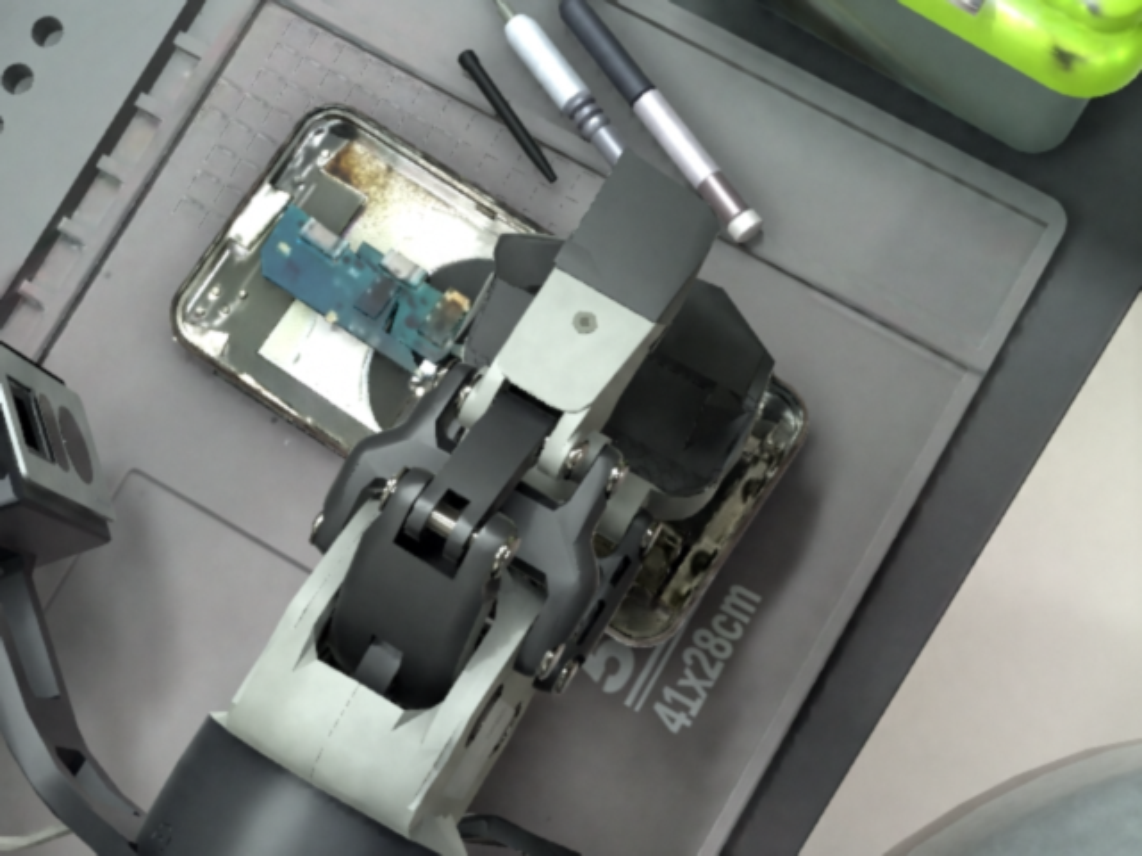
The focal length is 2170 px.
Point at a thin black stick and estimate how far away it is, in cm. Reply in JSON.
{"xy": [495, 93], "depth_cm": 50.9}
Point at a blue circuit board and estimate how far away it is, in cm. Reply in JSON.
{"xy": [347, 284], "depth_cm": 50.5}
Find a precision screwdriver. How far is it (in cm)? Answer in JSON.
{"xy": [520, 36], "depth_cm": 51.1}
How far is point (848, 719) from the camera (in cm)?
48.7
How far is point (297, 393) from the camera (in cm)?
50.5
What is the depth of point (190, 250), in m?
0.517
